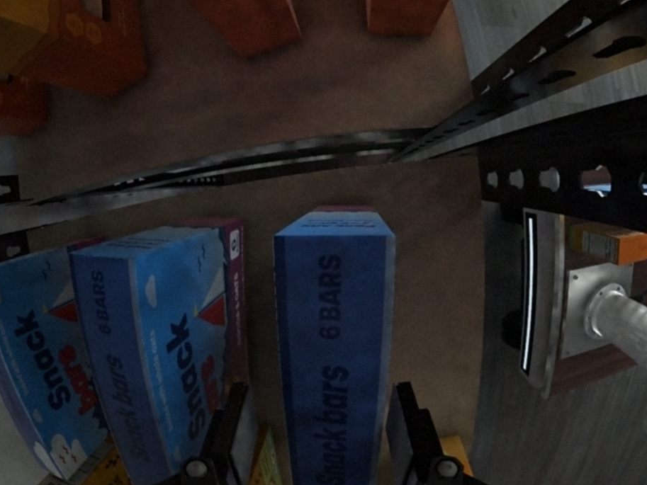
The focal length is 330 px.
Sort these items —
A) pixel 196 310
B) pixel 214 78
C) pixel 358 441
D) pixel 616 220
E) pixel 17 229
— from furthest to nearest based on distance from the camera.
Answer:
pixel 17 229
pixel 214 78
pixel 196 310
pixel 358 441
pixel 616 220

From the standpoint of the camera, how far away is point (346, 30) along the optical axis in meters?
0.208

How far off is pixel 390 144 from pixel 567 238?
0.438m

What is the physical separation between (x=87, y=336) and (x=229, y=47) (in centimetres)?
21.6

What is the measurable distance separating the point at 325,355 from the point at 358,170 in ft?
0.500

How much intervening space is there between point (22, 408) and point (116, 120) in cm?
23.8

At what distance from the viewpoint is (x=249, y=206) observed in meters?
0.240

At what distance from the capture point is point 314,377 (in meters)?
0.108

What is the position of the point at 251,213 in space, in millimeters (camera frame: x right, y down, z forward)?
(-53, -21, 241)

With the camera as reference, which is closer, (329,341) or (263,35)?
(329,341)

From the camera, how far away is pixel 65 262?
205 millimetres

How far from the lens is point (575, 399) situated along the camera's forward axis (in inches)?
39.59

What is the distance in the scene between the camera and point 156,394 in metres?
0.122

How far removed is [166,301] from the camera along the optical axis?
0.134 meters

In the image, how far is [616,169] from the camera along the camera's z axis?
8.2 cm

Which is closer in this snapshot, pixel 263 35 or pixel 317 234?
pixel 317 234

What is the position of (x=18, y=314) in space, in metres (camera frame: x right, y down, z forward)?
(-0.202, 0.047, 0.152)

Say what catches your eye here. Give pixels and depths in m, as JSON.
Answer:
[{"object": "blue box", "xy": [348, 258], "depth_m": 0.101}]
